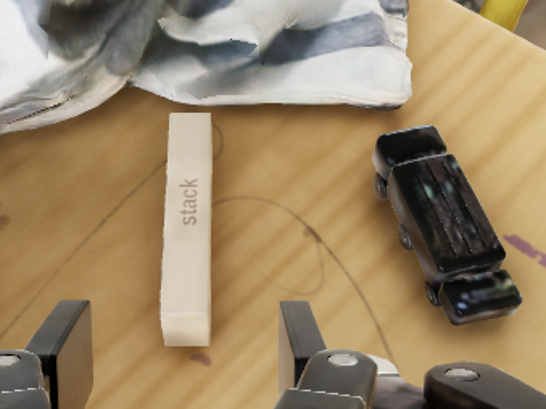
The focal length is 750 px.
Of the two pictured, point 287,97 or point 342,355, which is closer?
point 342,355

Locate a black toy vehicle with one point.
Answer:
(467,234)

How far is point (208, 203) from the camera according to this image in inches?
9.23

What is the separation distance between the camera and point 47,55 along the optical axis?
22.1 centimetres

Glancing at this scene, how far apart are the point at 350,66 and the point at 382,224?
0.06 metres

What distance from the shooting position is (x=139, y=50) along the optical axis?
26.8 cm

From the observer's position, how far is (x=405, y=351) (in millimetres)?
238

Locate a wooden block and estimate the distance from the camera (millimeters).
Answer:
(190, 300), 216 millimeters

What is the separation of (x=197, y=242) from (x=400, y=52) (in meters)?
0.11

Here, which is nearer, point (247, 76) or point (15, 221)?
point (15, 221)

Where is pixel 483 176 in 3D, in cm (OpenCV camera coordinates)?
(7.6, -1.0, 27.7)

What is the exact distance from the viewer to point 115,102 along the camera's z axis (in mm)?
287

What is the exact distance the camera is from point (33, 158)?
10.63 inches

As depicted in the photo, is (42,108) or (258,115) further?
(258,115)

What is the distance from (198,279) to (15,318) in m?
0.07

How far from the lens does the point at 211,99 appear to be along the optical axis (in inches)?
11.14

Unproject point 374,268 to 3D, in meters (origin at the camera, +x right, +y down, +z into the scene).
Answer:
(0.034, 0.021, 0.253)

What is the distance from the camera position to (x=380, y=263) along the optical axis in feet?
0.83

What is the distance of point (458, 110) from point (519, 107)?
0.02 metres
